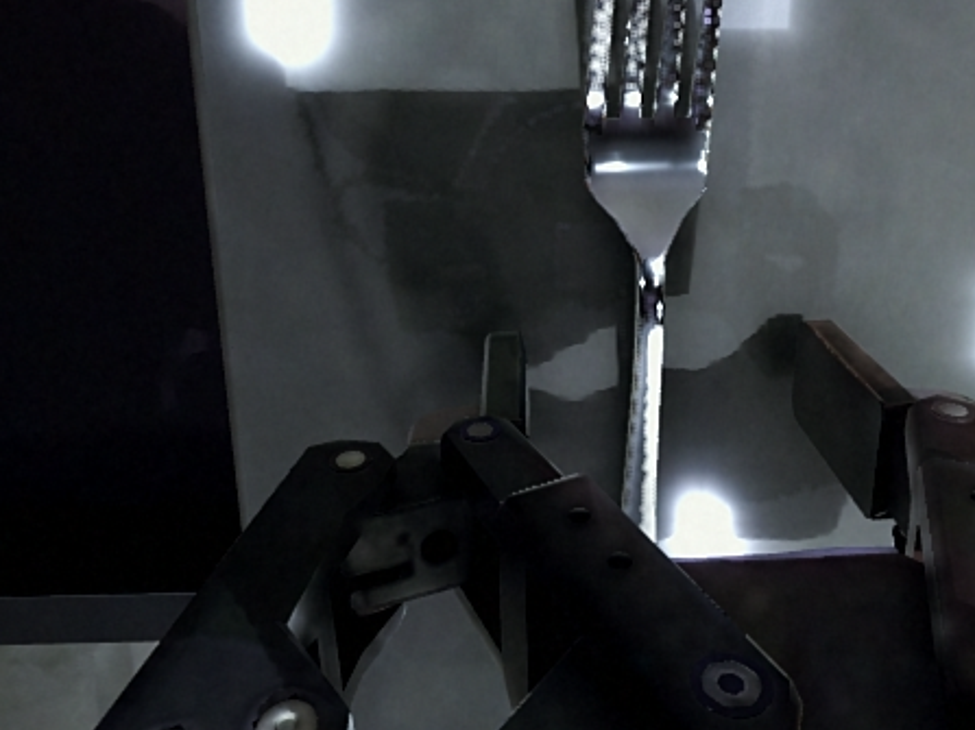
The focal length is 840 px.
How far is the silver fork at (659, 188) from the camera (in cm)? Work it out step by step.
Real size ≈ 2.3 cm
Edges: (587, 182), (702, 193)
Size in the image = √((702 - 587)² + (193 - 182)²) = 116 px
Distance = focal length · real size / size in the image = 840 · 2.3 / 116 = 16.7 cm
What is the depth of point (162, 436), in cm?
31.0
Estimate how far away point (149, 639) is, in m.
0.275
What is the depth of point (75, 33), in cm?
26.9
